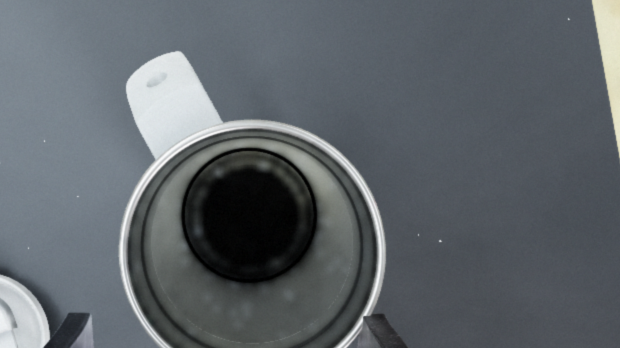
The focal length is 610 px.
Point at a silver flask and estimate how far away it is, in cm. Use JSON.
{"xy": [260, 283], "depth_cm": 41.6}
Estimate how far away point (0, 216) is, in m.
0.422
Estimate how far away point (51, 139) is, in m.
0.414
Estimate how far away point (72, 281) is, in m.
0.427
